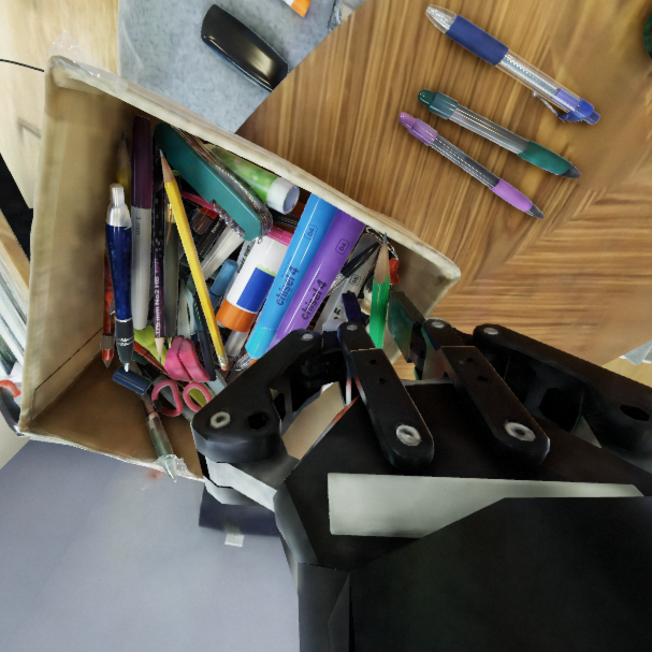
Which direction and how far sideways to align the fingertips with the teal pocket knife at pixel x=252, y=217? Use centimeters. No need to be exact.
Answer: left: 7 cm
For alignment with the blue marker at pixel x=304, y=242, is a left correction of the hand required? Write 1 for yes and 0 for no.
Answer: 1
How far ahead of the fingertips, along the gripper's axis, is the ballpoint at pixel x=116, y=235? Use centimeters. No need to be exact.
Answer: 3 cm
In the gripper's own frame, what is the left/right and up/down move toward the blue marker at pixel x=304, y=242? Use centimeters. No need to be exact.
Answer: left: 4 cm, up: 3 cm
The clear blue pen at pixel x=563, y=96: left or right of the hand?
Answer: right
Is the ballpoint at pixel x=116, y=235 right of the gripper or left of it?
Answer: left
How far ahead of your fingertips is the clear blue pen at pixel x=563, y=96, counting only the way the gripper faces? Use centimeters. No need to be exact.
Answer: 9 cm
